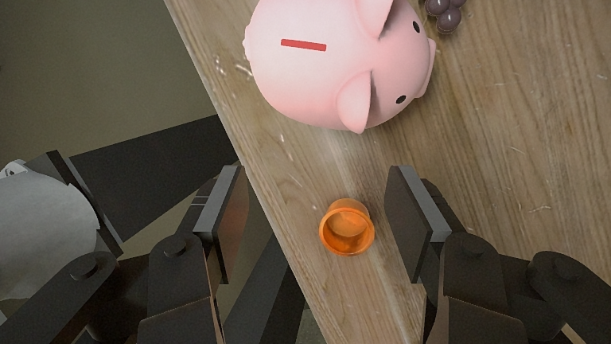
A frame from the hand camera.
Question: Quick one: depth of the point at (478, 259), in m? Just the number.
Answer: 0.068

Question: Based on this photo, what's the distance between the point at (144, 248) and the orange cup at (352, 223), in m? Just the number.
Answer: 1.589

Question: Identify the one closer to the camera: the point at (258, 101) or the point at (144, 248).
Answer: point at (258, 101)

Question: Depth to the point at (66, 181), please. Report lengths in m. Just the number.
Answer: 0.393

